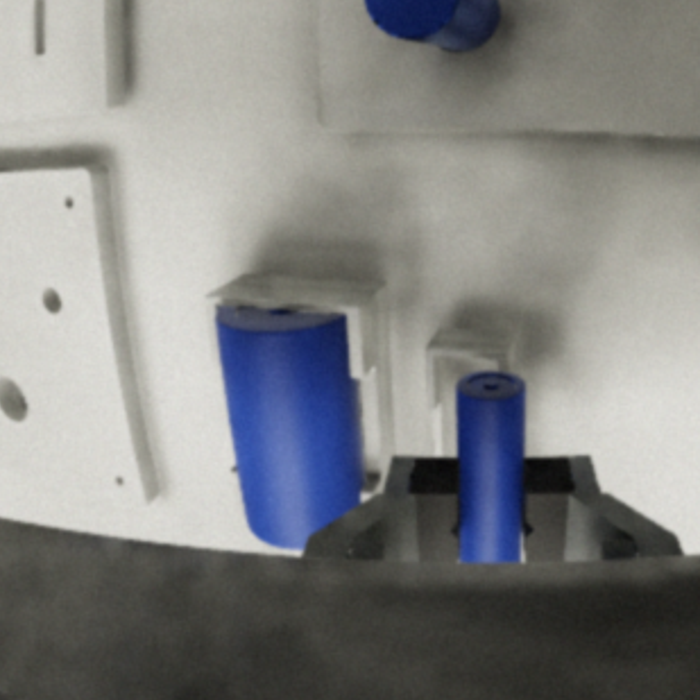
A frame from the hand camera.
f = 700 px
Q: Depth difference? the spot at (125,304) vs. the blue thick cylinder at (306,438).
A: 0.045 m
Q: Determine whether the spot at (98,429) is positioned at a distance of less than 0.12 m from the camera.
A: No
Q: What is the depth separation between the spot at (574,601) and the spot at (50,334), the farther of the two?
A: 0.122 m
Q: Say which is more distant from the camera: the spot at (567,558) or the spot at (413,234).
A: The spot at (413,234)
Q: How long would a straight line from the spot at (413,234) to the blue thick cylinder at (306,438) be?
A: 0.054 m
